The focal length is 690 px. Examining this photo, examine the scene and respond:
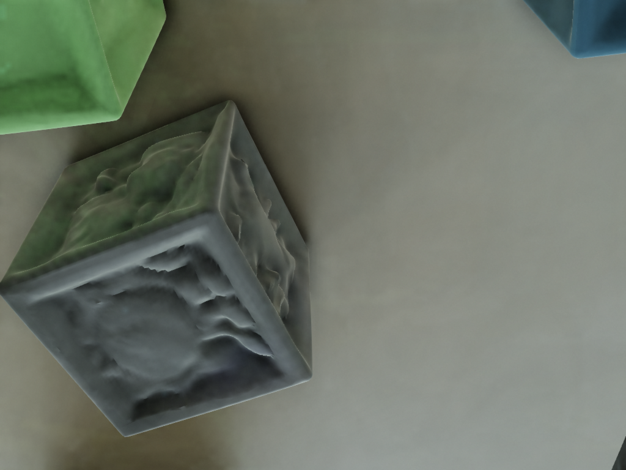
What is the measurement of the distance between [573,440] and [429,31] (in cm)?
17.8

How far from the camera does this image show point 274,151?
0.197m

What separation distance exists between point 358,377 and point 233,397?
8.4cm

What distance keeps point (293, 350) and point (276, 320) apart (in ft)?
0.035

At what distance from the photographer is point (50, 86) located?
0.128 meters

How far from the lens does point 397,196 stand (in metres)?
0.207

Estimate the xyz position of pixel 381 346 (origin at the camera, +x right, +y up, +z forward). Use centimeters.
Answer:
(2.4, -3.9, 24.1)

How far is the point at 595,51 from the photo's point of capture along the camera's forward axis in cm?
12.5

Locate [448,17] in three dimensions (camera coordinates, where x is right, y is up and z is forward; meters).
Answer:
(0.035, 0.055, 0.177)

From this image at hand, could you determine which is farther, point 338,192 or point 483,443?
point 483,443

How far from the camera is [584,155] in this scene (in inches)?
7.89

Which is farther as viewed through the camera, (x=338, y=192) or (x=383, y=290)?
(x=383, y=290)

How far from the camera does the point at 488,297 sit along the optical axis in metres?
0.230

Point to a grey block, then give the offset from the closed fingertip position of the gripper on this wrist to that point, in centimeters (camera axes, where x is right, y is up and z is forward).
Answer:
(165, 308), offset (-3.2, 0.4, 5.6)

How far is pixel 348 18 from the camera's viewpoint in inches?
6.95

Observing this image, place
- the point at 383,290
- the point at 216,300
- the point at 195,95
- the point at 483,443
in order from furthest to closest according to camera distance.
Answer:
the point at 483,443
the point at 383,290
the point at 195,95
the point at 216,300

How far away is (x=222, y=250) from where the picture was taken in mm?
148

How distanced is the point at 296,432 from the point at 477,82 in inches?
5.90
